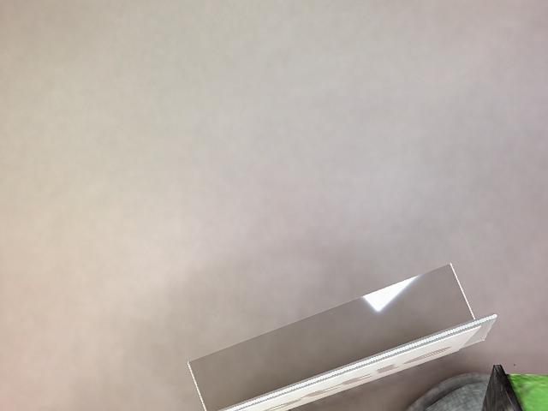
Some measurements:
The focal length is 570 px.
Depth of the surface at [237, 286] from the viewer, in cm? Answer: 25.3
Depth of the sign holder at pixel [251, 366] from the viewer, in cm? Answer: 24.9
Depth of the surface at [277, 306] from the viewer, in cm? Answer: 24.9
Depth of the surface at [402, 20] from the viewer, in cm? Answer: 24.4
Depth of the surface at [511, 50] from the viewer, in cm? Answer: 23.5
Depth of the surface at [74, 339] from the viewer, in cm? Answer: 26.7
